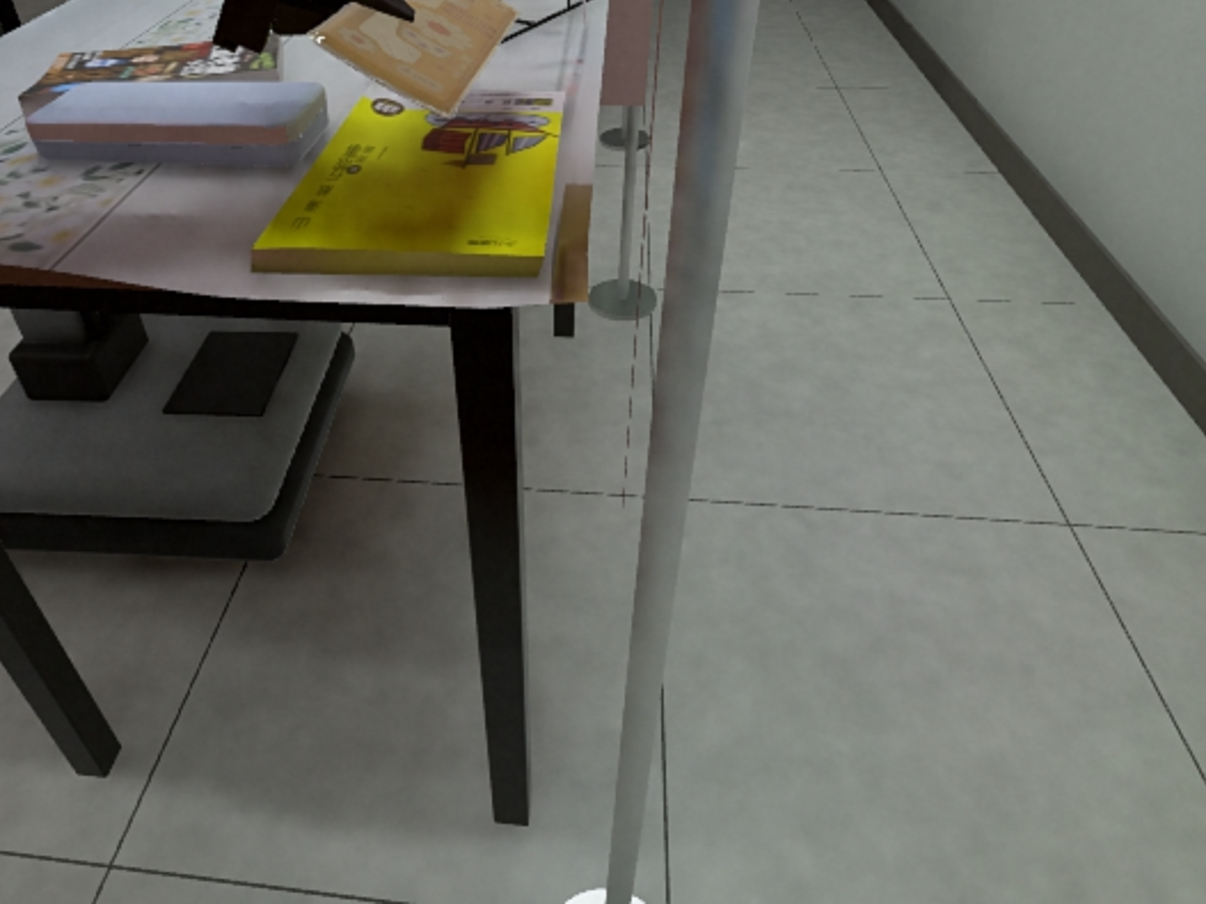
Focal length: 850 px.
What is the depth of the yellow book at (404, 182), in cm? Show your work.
Real span ≈ 15.9 cm
Endpoints: (304, 176), (553, 191)
Span in pixels = √((553 − 304)² + (191 − 176)²) = 249 px
Distance = focal length × real span ÷ span in pixels = 850 × 15.9 ÷ 249 = 54.3 cm
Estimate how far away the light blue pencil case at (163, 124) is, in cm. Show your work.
Real span ≈ 21.1 cm
Endpoints: (25, 124), (329, 124)
Span in pixels = 329 − 25 = 304 px
Distance = focal length × real span ÷ span in pixels = 850 × 21.1 ÷ 304 = 59.0 cm
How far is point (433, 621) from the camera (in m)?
1.16
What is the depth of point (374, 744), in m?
1.02
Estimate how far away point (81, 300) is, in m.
0.57
